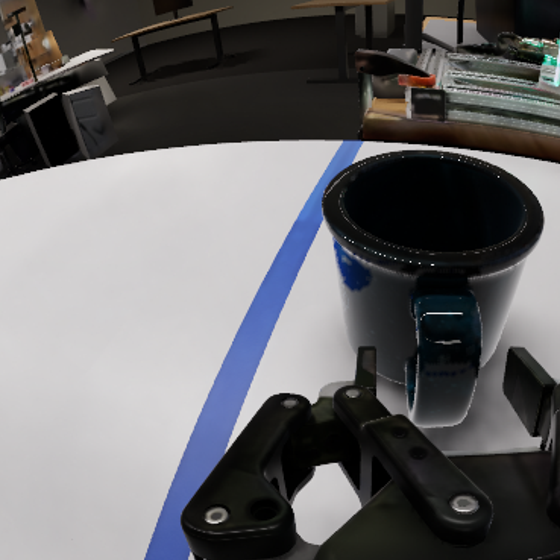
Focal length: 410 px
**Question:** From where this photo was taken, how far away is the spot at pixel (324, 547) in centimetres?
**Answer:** Around 6.5 centimeters.

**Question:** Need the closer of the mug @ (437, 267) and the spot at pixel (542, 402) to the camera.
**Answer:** The spot at pixel (542, 402).

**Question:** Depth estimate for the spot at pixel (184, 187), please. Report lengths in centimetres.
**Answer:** Around 43.4 centimeters.

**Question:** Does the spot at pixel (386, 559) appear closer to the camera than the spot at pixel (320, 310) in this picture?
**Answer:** Yes.

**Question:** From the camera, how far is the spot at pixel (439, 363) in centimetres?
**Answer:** Around 13.6 centimeters.

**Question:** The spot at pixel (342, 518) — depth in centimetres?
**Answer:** Around 16.2 centimeters.

